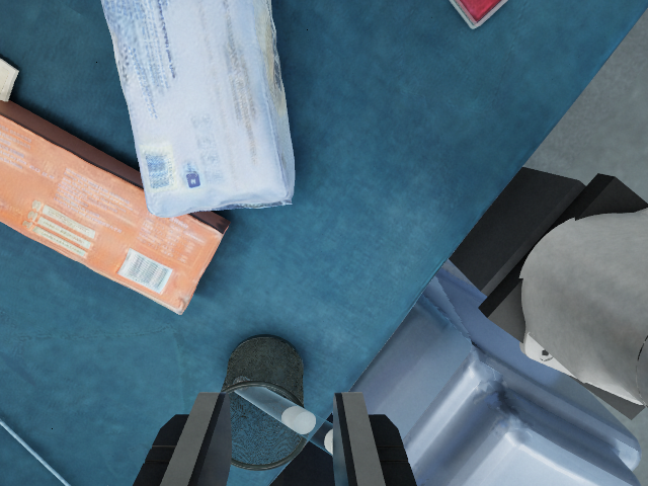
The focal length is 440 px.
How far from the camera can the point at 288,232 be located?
43.6 centimetres

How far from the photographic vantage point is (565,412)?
0.565 m

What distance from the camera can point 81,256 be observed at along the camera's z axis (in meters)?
0.382

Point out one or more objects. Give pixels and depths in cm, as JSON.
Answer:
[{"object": "light purple wipes pack", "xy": [229, 80], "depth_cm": 29.4}, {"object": "orange box", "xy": [84, 200], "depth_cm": 36.5}]

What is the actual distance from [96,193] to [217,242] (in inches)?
4.22

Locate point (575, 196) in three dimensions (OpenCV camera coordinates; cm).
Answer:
(24.1, -4.4, 44.0)

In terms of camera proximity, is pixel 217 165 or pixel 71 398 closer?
pixel 217 165

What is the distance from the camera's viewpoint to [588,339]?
0.360m

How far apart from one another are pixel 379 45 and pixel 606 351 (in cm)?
30.5

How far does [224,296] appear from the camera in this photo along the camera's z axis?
452mm

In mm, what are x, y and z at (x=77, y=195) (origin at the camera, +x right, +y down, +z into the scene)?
(-207, -39, 364)

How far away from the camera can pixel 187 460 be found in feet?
0.277

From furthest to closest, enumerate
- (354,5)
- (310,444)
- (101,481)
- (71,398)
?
(310,444), (101,481), (71,398), (354,5)

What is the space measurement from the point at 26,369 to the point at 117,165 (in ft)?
0.839

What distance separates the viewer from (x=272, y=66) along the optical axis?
12.85 inches

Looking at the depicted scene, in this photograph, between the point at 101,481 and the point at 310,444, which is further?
the point at 310,444

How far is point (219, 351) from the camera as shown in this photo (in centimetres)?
46.9

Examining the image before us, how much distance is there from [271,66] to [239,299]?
23.3 centimetres
